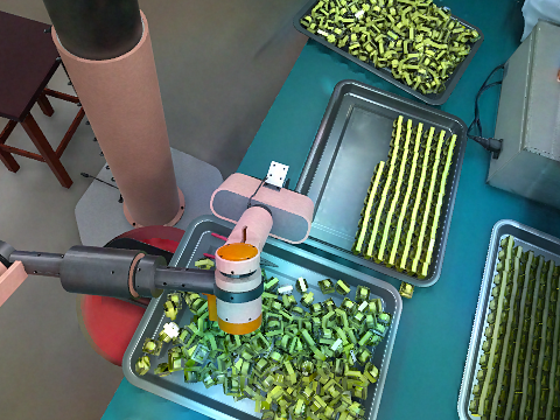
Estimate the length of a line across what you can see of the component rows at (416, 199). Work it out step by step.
True size ≈ 11.9 cm
Edges: (379, 190), (441, 205)
Apparent size = √((441 − 379)² + (205 − 190)²) = 64 px
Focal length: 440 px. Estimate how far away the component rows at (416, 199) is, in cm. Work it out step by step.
Distance = focal length × true size / apparent size = 440 × 11.9 / 64 = 81.8 cm
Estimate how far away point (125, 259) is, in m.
0.52
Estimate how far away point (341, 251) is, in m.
0.78
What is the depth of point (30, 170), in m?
1.59
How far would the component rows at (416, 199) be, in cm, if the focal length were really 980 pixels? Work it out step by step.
Distance = focal length × true size / apparent size = 980 × 11.9 / 64 = 182.2 cm
